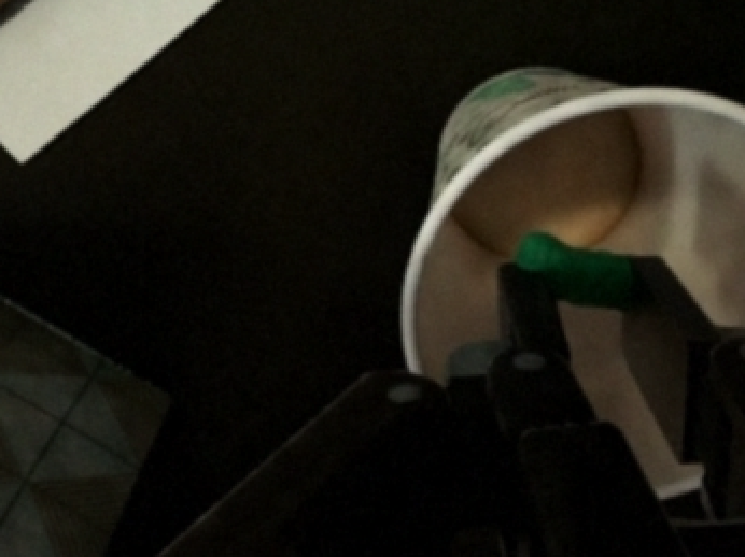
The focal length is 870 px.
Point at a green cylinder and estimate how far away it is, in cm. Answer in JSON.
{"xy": [578, 278], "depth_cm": 16.1}
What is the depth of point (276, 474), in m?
0.101
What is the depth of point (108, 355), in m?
0.295
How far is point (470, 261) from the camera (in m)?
0.257
